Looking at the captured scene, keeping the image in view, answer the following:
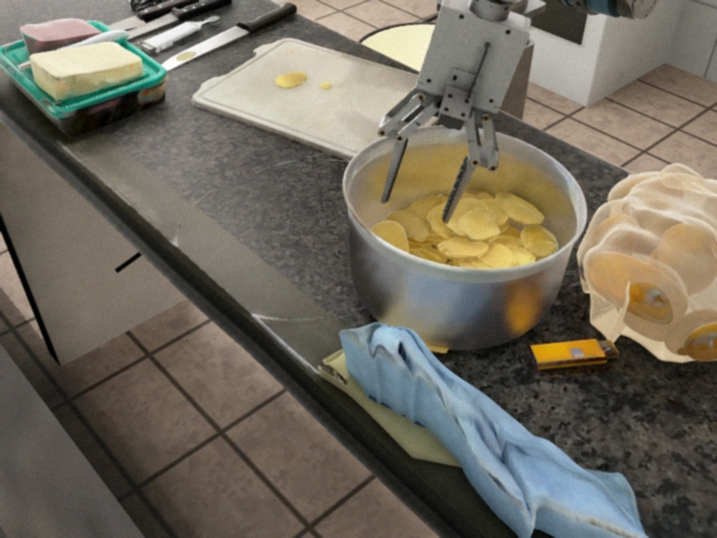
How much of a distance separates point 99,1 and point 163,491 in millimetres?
1062

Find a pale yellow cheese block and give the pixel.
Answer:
(75, 72)

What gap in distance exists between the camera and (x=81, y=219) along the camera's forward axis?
1.82 meters

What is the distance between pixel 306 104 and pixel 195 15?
0.41 meters

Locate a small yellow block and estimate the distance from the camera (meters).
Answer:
(595,348), 0.798 meters

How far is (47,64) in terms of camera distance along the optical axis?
111.7 cm

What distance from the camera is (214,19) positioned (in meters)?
1.43

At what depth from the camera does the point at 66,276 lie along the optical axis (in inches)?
73.59

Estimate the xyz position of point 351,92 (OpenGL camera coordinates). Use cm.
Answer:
(-1.1, 28.1, -121.3)

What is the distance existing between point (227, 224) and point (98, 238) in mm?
1021

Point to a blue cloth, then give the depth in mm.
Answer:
[470,429], 663 mm

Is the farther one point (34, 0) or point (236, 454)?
point (236, 454)

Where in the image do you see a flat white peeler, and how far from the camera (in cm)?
[169,39], 134.5 cm

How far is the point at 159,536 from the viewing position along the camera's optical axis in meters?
1.64

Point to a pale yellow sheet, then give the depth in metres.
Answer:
(432, 451), 0.706 metres

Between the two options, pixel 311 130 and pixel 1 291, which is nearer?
pixel 311 130

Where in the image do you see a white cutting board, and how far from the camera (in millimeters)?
(320, 122), 1145 millimeters

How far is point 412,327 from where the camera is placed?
78.7 centimetres

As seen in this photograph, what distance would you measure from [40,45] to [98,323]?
989 millimetres

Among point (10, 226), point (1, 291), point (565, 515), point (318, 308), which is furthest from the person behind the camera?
point (1, 291)

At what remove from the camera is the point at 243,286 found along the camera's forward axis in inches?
34.88

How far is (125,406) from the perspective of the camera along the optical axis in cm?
190.6

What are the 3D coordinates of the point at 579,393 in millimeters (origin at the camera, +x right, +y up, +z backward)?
(223, -126, -766)
